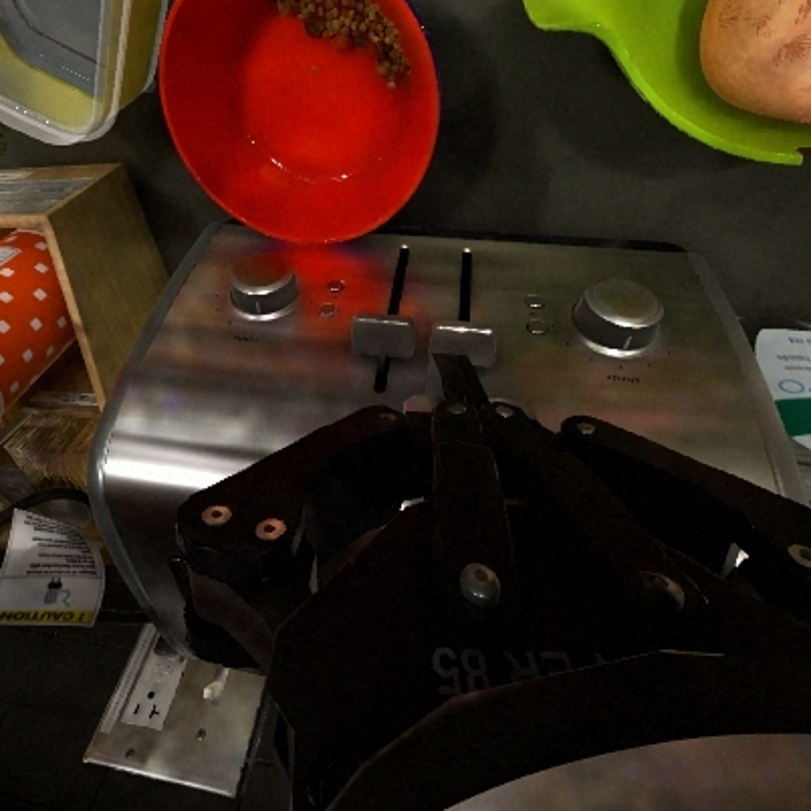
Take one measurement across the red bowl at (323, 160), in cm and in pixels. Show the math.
Real span ≈ 13.8 cm
Opposite edges: (159, 88), (437, 88)
Apparent span = 437 - 159 = 278 px
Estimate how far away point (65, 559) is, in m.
0.33
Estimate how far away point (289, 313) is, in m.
0.25
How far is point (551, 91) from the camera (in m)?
0.27
